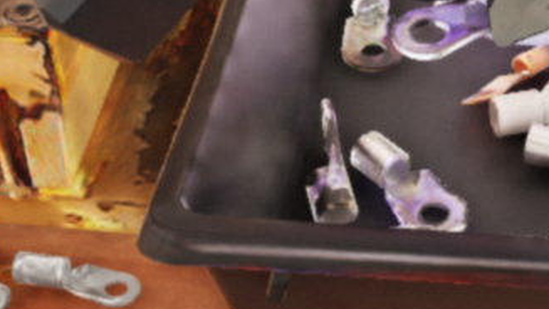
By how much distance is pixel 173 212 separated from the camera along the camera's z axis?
1.241 ft

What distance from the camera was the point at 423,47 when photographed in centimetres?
40.0

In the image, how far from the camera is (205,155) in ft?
1.322

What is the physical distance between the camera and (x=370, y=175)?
45.9 cm

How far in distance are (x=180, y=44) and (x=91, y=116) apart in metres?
0.059

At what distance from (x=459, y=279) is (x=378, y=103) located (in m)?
0.142

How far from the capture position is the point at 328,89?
50.3 cm

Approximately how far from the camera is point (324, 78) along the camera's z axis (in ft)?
1.665

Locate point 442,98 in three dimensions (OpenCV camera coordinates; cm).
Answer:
(5.7, -1.9, 49.5)

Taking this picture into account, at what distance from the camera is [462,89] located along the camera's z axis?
498 mm

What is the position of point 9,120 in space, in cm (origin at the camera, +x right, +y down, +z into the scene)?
(-7.9, -1.0, 44.0)

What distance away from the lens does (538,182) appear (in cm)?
46.3

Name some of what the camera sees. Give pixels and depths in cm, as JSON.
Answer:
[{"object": "copper terminal", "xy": [531, 61], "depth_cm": 48.9}, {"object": "metal terminal", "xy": [455, 17], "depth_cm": 40.7}]
